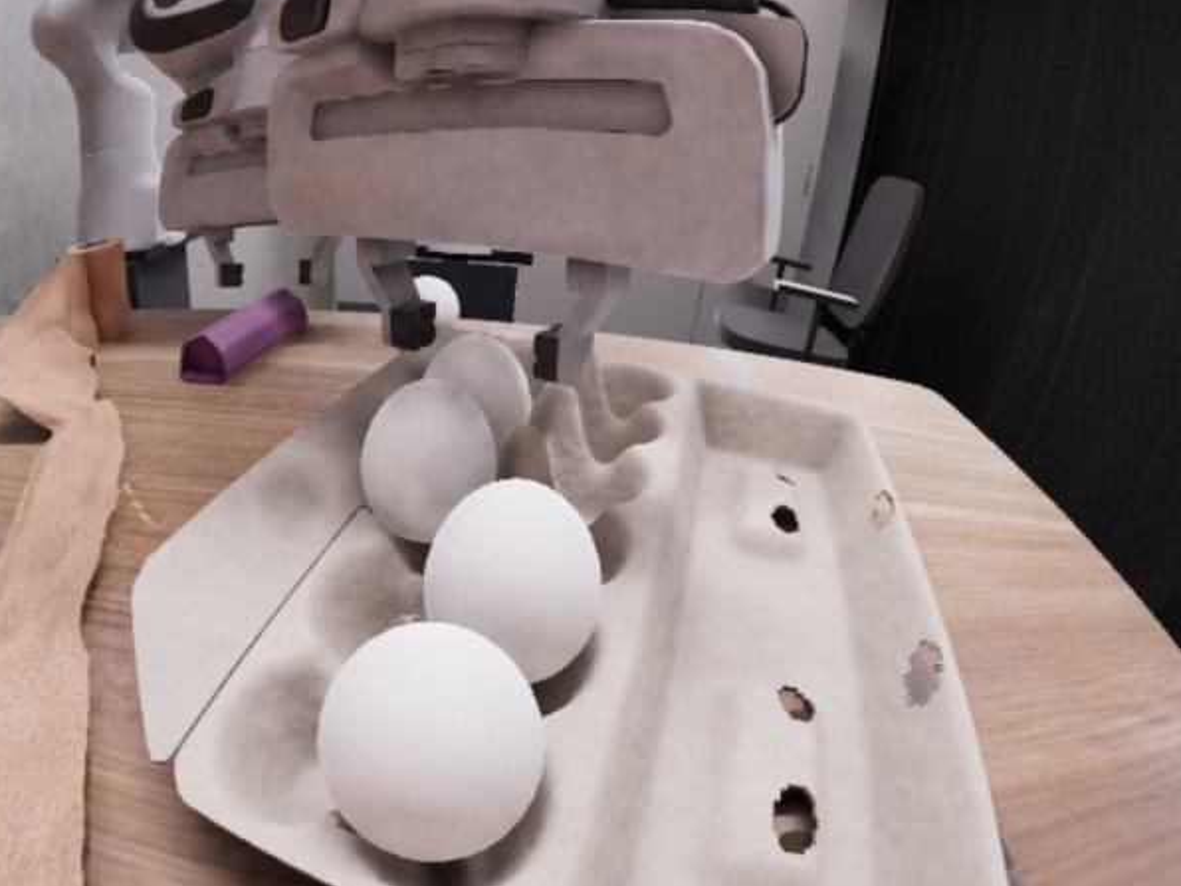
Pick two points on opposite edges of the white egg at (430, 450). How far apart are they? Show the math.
Actual size: about 4.6 cm
Edge pixels: (372, 509), (477, 404)
Apparent size = sqrt((477 - 372)^2 + (509 - 404)^2) = 148 px
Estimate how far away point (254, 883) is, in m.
0.111
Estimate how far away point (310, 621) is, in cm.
14.6
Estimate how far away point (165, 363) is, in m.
0.343
